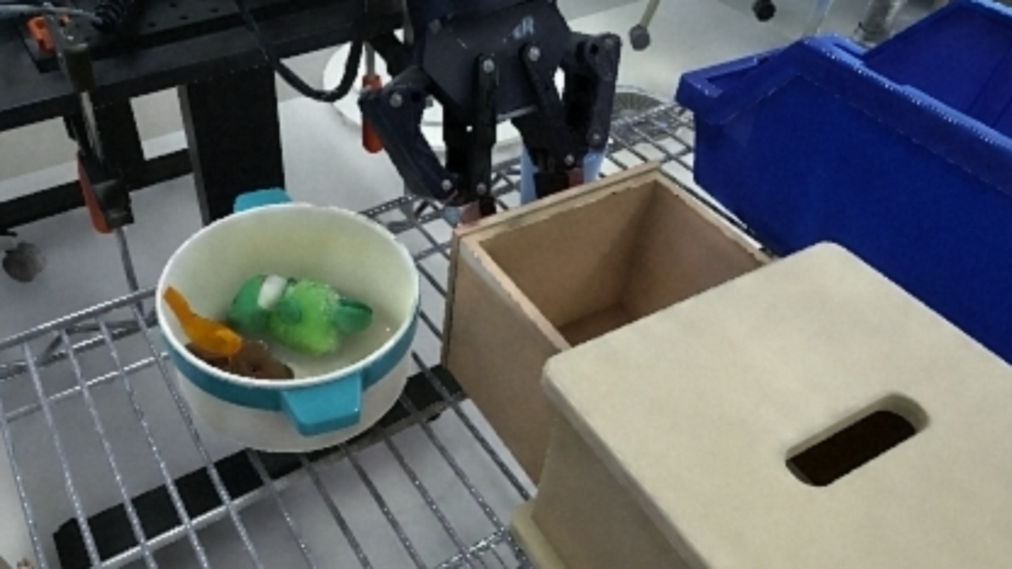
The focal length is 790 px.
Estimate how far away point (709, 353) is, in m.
0.285
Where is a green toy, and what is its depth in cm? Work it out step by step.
Location: (293, 302)
Edges: (238, 290), (358, 333)
Apparent size = √((358 − 238)² + (333 − 290)²) = 127 px
Real size ≈ 6.8 cm
Distance from the camera = focal length × real size / apparent size = 790 × 6.8 / 127 = 42.3 cm
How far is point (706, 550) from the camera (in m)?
0.230
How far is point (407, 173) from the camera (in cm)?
38.1
